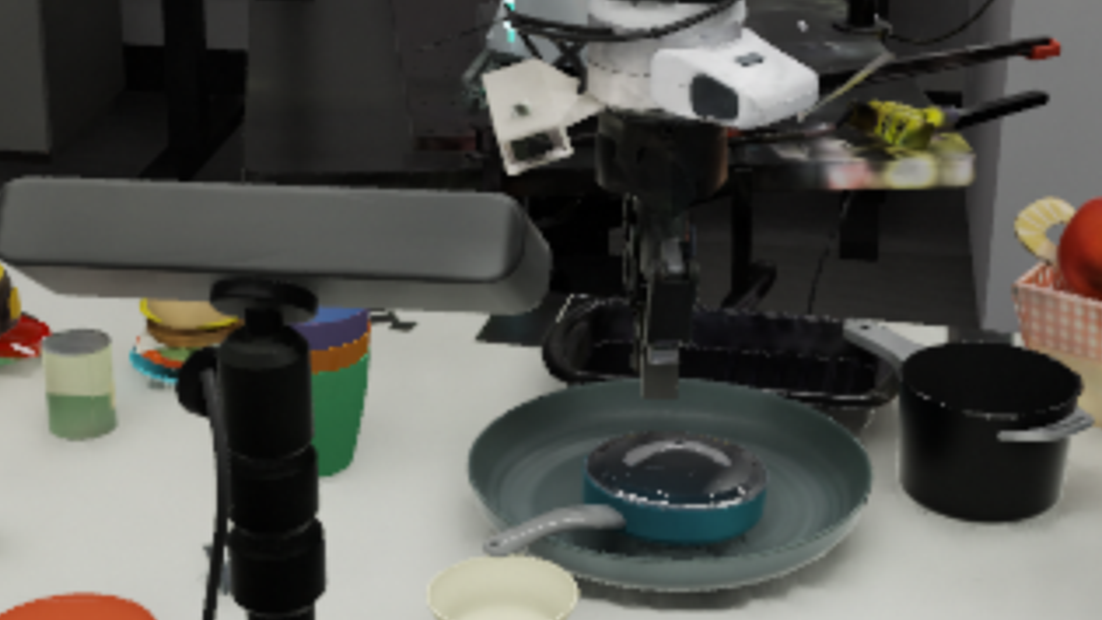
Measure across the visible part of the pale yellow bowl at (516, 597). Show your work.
True span ≈ 7.8 cm
Edge pixels: (430, 612), (573, 612)
Span in pixels = 573 - 430 = 143 px
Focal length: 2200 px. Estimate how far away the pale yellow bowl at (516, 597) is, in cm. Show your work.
Distance = focal length · true span / span in pixels = 2200 · 7.8 / 143 = 120.0 cm
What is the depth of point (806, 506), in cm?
137.4
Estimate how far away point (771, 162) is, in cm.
182.3
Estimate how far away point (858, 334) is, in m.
1.466
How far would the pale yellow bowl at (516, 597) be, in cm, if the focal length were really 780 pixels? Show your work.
Distance = focal length · true span / span in pixels = 780 · 7.8 / 143 = 42.5 cm
